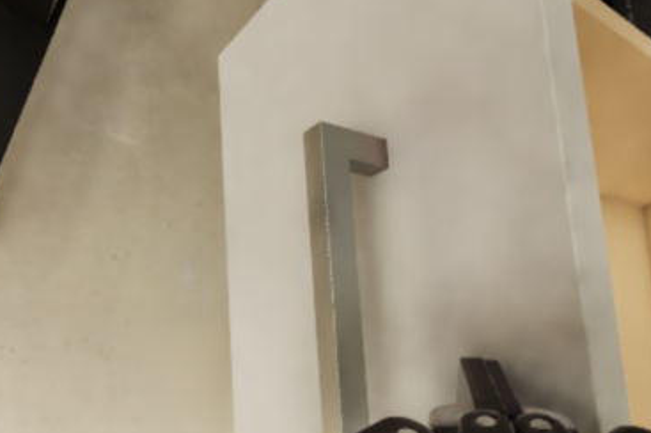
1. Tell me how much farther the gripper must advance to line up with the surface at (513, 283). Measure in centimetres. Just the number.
0.7
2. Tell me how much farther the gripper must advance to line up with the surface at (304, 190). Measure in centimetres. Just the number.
10.5
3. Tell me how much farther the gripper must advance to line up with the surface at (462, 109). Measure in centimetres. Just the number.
4.0
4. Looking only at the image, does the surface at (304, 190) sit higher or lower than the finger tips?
higher
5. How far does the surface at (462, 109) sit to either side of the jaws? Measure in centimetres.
0.2 to the left
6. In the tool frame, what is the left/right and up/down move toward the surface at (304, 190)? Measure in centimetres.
6.6 to the left, 5.0 up
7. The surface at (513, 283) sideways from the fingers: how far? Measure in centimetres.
1.1 to the right
